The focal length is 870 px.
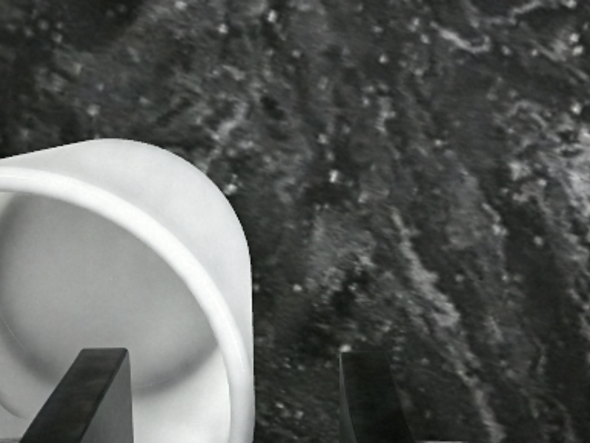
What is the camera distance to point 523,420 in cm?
21.7

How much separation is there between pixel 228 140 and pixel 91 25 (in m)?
0.04

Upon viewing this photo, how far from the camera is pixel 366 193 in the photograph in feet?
0.67

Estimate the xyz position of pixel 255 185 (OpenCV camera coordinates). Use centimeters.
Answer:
(-0.9, -0.8, 20.5)

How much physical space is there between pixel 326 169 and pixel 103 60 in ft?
0.19

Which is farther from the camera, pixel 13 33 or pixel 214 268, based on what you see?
pixel 13 33

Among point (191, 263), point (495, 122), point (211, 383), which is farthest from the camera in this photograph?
point (495, 122)

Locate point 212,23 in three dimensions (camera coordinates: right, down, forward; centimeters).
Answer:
(-1.9, -4.5, 19.8)

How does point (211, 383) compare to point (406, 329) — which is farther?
point (406, 329)

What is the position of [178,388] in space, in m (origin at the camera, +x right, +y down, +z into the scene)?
(-0.027, 0.039, 0.201)

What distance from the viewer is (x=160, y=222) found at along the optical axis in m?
0.12

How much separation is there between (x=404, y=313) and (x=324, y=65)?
62 millimetres

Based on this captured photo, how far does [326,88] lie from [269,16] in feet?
0.07

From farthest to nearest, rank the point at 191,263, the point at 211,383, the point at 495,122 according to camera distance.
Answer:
the point at 495,122 → the point at 211,383 → the point at 191,263

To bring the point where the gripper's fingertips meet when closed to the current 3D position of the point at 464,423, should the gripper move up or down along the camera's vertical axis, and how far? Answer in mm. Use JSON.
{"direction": "down", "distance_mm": 22}

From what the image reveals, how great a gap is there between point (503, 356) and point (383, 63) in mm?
77

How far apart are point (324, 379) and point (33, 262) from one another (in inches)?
2.96

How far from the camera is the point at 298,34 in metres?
0.20

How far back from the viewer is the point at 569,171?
20.5 cm

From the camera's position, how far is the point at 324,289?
210 mm

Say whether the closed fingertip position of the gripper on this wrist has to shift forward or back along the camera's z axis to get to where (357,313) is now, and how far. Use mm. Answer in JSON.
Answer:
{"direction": "forward", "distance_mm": 76}

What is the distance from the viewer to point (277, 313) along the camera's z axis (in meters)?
0.21

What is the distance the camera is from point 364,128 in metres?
0.20

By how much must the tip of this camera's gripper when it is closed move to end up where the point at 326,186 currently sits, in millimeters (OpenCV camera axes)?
(16, -37, 71)

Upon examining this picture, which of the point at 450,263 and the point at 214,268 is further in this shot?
the point at 450,263

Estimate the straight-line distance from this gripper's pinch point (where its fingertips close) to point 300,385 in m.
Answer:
0.08

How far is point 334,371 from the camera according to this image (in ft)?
0.70
